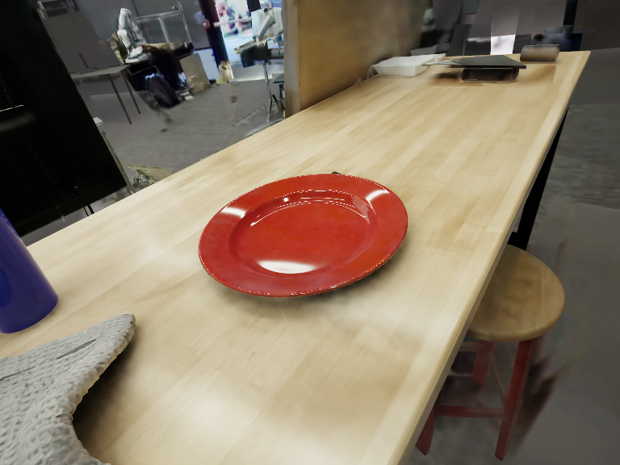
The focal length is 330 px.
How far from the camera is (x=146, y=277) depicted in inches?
15.92

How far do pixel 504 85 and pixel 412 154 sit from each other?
0.474 meters

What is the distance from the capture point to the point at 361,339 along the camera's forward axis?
28.8cm

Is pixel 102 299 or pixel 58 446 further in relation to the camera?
pixel 102 299

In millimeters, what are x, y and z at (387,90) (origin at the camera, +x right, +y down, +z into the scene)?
(229, -421, 971)

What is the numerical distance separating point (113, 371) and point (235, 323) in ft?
0.375

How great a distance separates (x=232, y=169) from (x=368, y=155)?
0.871 ft

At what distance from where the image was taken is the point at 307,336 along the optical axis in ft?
0.981

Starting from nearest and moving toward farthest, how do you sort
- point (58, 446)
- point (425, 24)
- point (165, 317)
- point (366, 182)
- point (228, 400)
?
point (58, 446)
point (228, 400)
point (165, 317)
point (366, 182)
point (425, 24)

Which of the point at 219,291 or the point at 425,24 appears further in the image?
the point at 425,24

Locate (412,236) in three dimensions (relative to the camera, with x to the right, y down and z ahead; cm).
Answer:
(12.4, 0.5, 39.4)

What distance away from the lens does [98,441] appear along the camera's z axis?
248 millimetres

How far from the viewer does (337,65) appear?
1.002 m

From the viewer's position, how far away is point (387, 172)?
0.542 meters

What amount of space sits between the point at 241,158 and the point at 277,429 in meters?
0.554

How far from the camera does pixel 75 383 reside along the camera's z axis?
235mm

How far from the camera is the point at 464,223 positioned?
40.1 centimetres
